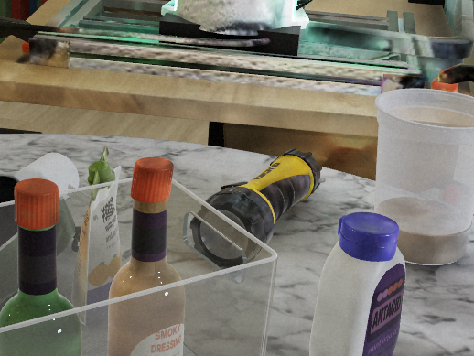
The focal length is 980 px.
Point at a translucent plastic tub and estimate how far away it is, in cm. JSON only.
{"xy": [428, 152], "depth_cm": 85.7}
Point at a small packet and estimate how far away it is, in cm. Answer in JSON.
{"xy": [102, 168], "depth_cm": 73.9}
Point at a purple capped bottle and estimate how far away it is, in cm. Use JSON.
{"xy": [369, 309], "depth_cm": 65.0}
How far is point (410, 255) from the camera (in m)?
0.90
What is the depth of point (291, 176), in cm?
96.1
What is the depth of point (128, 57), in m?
1.20
